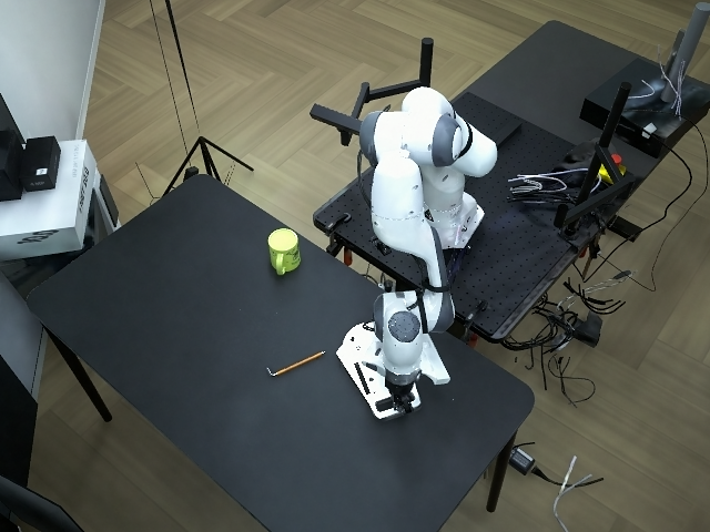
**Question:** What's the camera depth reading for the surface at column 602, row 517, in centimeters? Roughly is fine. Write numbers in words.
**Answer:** Two hundred thirty-nine centimetres.

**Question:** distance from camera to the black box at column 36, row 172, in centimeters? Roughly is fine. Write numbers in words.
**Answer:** Two hundred forty-five centimetres.

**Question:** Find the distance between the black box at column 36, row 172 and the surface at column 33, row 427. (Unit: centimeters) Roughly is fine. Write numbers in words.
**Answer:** Ninety-three centimetres.

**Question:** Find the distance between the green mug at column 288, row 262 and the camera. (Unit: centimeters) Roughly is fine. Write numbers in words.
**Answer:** Two hundred six centimetres.

